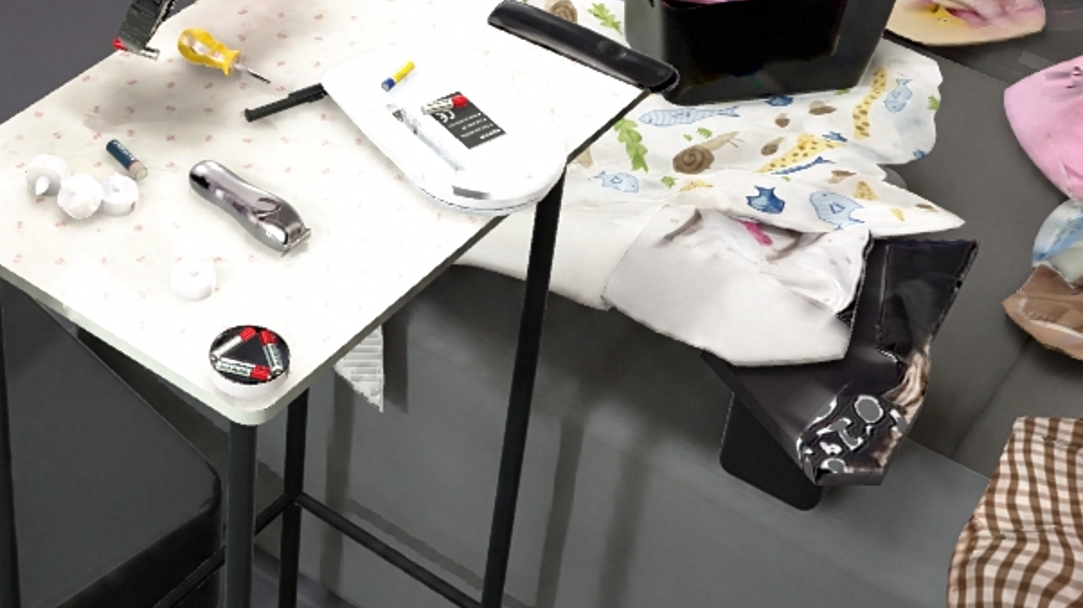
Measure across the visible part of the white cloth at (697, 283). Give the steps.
Actual size ~ 25.8 cm
Edges: (611, 273), (857, 302)
Apparent size = sqrt((857 - 611)**2 + (302 - 273)**2) = 248 px
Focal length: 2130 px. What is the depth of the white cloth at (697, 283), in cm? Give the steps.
Distance = focal length * actual size / apparent size = 2130 * 25.8 / 248 = 221.6 cm
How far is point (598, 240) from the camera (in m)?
2.365
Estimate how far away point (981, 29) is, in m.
3.126
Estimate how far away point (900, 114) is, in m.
2.580
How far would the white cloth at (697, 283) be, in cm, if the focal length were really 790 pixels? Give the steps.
Distance = focal length * actual size / apparent size = 790 * 25.8 / 248 = 82.2 cm
